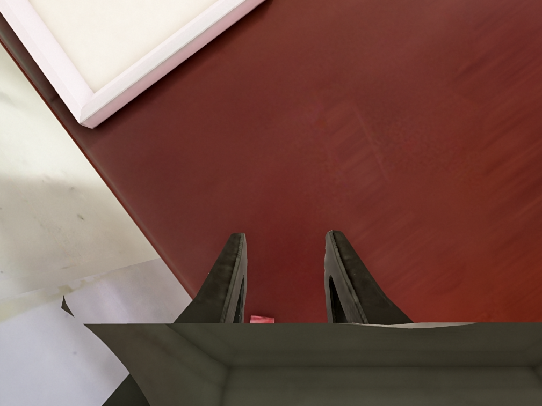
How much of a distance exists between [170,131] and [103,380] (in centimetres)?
38.4

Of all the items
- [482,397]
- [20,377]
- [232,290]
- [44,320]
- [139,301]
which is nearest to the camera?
[482,397]

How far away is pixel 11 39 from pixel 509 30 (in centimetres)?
29.8

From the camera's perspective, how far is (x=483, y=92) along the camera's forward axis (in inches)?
6.98

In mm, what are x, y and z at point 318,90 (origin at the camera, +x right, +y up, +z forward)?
(28, 67, 182)

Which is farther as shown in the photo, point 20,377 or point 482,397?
point 20,377

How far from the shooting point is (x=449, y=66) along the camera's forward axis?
0.178 m

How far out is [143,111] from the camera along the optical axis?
0.187 metres

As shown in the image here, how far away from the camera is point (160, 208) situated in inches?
7.38

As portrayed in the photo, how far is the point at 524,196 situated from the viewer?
0.177 meters

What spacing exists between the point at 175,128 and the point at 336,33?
111 mm

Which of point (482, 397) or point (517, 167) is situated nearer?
point (482, 397)

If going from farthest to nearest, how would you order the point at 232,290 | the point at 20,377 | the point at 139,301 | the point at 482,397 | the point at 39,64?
the point at 139,301 → the point at 20,377 → the point at 39,64 → the point at 232,290 → the point at 482,397

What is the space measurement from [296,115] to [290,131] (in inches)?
0.40

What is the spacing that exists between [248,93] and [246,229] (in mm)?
82

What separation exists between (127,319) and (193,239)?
1.363ft

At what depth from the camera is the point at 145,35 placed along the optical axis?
18.1 cm

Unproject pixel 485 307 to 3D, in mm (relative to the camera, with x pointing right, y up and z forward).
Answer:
(126, -61, 179)

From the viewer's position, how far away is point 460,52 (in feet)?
0.582

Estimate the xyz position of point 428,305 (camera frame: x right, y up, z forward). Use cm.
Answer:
(9.3, -6.1, 18.1)

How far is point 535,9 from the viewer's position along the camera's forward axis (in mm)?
175

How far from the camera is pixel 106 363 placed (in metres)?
0.422

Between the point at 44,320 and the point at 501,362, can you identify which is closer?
the point at 501,362
